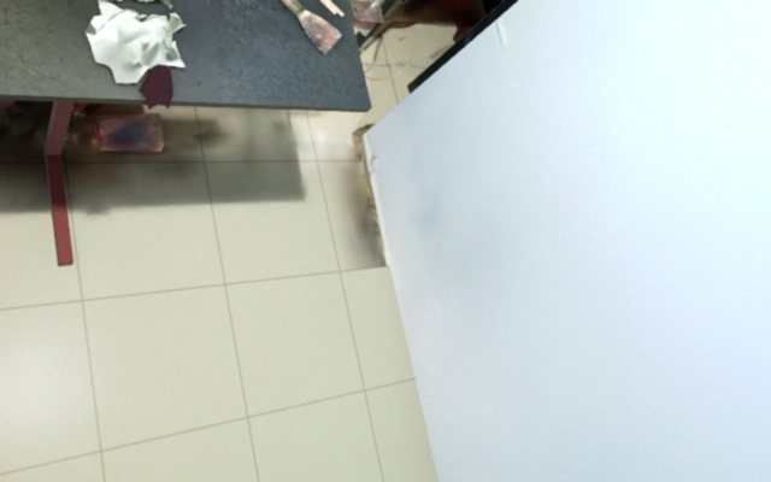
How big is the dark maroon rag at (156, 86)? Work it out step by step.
Actual size: about 6.9 cm
Endpoints: (156, 67), (156, 105)
Size in pixels = 105 - 67 = 38 px
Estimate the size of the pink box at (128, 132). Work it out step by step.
Actual size: about 18.7 cm
Endpoints: (96, 132), (162, 132)
Size in pixels = 162 - 96 = 66 px
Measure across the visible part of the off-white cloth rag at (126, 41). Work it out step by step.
Actual size: about 14.7 cm
Endpoints: (89, 40), (175, 43)
Size in pixels = sqrt((175 - 89)^2 + (43 - 40)^2) = 86 px
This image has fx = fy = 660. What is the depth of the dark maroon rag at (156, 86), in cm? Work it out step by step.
Depth = focal length * actual size / size in pixels = 660 * 6.9 / 38 = 119.8 cm
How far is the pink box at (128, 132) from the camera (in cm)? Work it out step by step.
Depth = focal length * actual size / size in pixels = 660 * 18.7 / 66 = 187.0 cm
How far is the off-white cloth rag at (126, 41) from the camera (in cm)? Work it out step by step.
Depth = focal length * actual size / size in pixels = 660 * 14.7 / 86 = 112.8 cm
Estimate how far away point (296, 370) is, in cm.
205.5
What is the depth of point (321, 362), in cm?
210.5
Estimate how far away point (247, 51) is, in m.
1.29
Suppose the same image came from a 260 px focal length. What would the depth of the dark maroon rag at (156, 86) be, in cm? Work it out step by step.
Depth = focal length * actual size / size in pixels = 260 * 6.9 / 38 = 47.2 cm
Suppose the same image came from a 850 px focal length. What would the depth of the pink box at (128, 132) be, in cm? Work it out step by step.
Depth = focal length * actual size / size in pixels = 850 * 18.7 / 66 = 240.8 cm
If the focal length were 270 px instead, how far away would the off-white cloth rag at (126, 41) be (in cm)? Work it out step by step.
Depth = focal length * actual size / size in pixels = 270 * 14.7 / 86 = 46.2 cm
